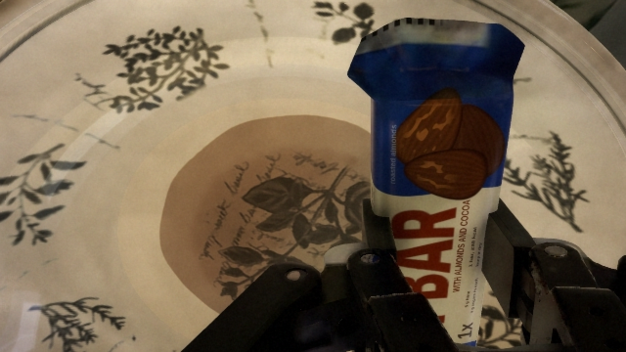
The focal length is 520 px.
**Question:** The wrapped snack bar at (425,87) — depth? (Unit: centimeters) Format: JSON
**Answer:** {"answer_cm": 13}

**Question:** Compare the depth of point (320,100) and point (445,125). Which is farther? Format: JSON
**Answer:** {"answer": "point (320,100)"}

**Question:** Estimate depth: point (24,275). (Unit: centimeters) Format: JSON
**Answer:** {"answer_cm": 27}

